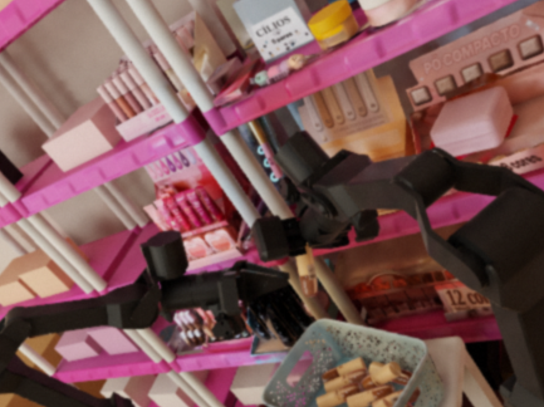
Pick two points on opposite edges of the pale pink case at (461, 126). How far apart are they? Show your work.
Actual size: about 13.2 cm
Edges: (431, 136), (512, 112)
Apparent size = sqrt((512 - 431)^2 + (136 - 112)^2) = 84 px
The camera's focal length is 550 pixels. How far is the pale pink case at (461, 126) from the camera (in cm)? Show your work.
Distance = focal length * actual size / apparent size = 550 * 13.2 / 84 = 86.4 cm
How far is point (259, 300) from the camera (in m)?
1.378
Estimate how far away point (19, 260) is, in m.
1.821
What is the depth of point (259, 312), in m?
1.309
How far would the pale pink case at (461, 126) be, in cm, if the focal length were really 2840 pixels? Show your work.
Distance = focal length * actual size / apparent size = 2840 * 13.2 / 84 = 446.3 cm
